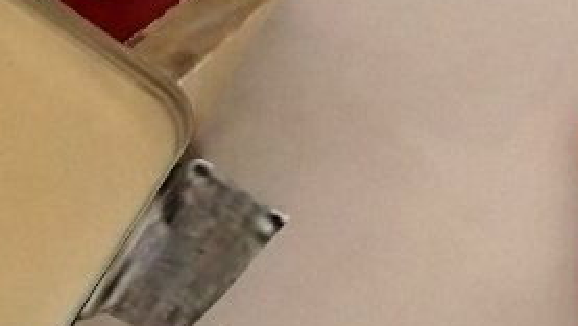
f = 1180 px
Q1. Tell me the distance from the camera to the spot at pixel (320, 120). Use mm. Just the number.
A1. 281

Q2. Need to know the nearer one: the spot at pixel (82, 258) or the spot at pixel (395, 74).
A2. spot at pixel (82, 258)

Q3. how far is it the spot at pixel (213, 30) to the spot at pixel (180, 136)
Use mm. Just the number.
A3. 45

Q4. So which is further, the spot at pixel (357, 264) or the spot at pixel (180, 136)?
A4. spot at pixel (357, 264)

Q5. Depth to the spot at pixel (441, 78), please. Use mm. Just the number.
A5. 272

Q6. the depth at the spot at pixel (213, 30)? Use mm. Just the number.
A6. 216

